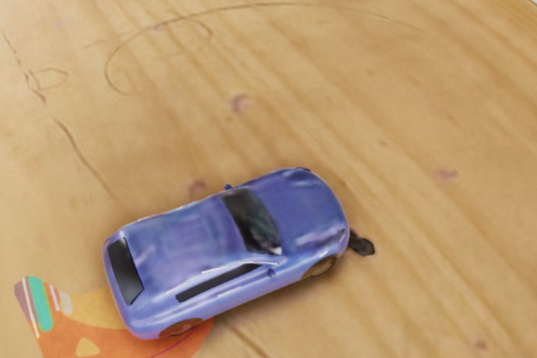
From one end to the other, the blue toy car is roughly 67 mm.
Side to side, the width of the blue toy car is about 30 mm.
